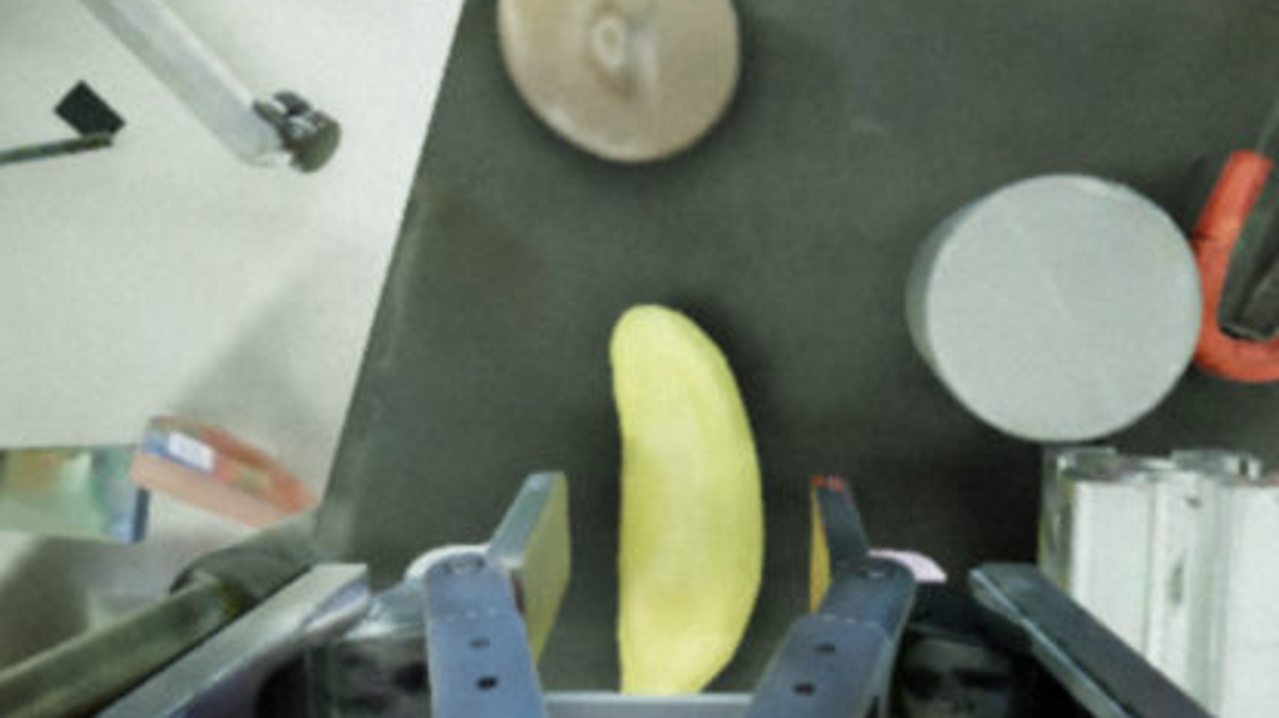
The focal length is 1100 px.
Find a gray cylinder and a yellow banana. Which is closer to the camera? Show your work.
Gray cylinder: at (1120, 291), depth ≈ 17.3 cm
Yellow banana: at (664, 556), depth ≈ 22.2 cm
Depths: 17.3 < 22.2
Closer: gray cylinder
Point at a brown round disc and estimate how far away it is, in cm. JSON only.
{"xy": [633, 1], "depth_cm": 23.4}
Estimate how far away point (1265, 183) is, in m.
0.208
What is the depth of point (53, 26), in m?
1.010
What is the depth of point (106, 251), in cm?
102.4
